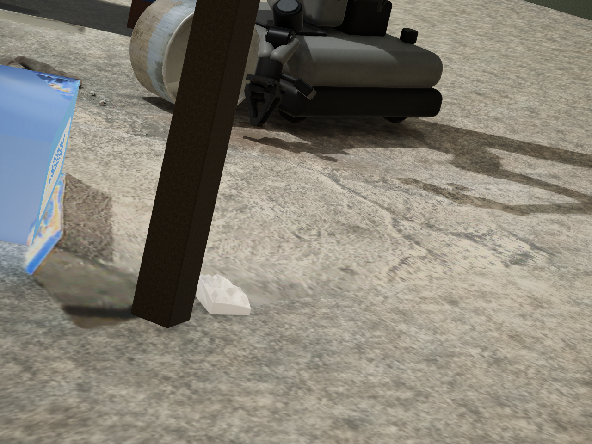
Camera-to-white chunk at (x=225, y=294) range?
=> ~3.32 m
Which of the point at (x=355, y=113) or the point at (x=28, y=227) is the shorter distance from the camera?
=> the point at (x=28, y=227)
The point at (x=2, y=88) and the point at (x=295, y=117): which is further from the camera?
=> the point at (x=295, y=117)
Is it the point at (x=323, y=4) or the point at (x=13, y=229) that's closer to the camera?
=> the point at (x=13, y=229)
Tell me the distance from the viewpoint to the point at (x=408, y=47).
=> ~4.85 m
